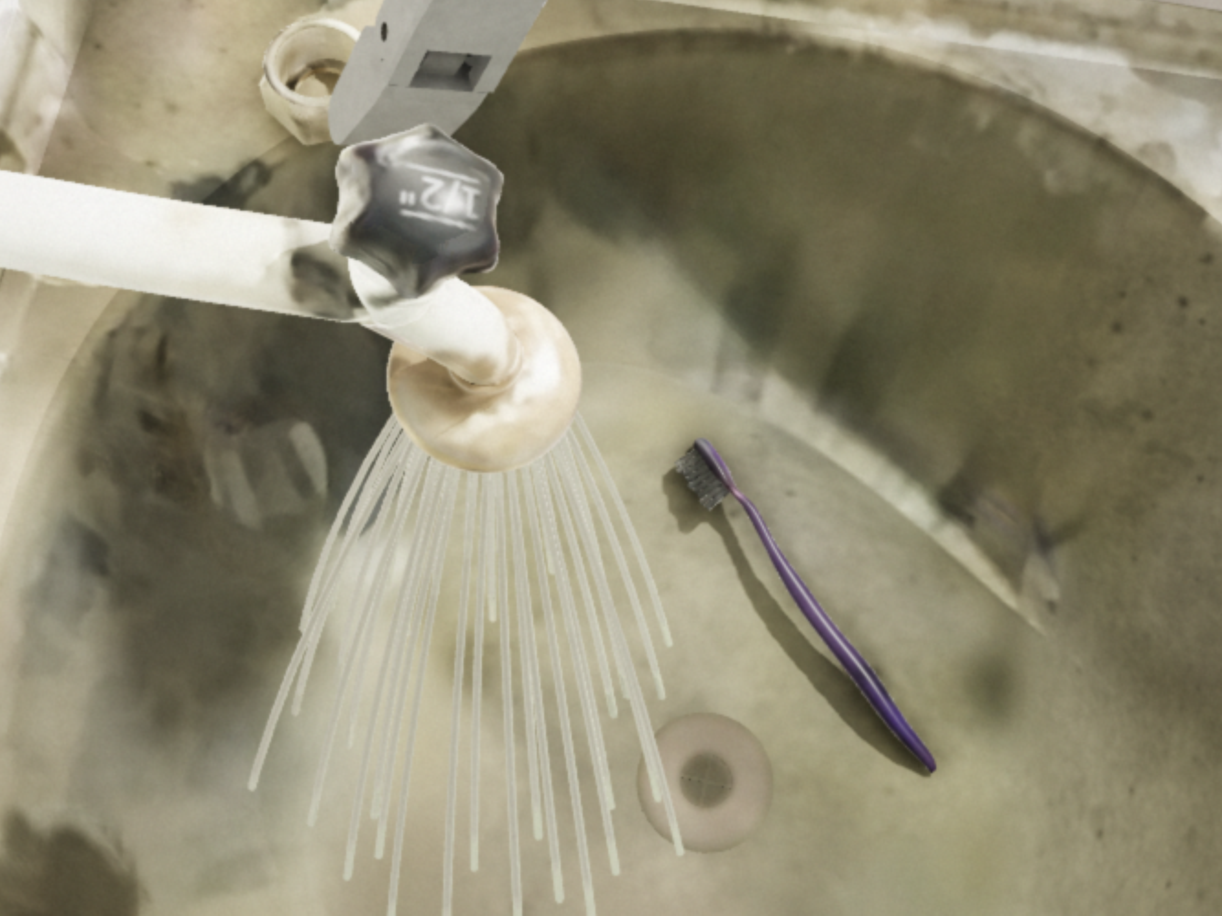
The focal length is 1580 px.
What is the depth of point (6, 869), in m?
0.493
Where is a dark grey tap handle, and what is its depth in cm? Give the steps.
Pixel: (444, 222)
Edge pixels: (410, 298), (420, 124)
Apparent size = √((420 - 410)² + (298 - 124)²) = 174 px
True size ≈ 3.2 cm
Depth = focal length × true size / apparent size = 1580 × 3.2 / 174 = 29.1 cm
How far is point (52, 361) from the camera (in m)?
0.537
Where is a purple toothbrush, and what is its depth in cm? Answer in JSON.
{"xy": [702, 479], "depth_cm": 74.0}
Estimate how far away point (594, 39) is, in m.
0.606
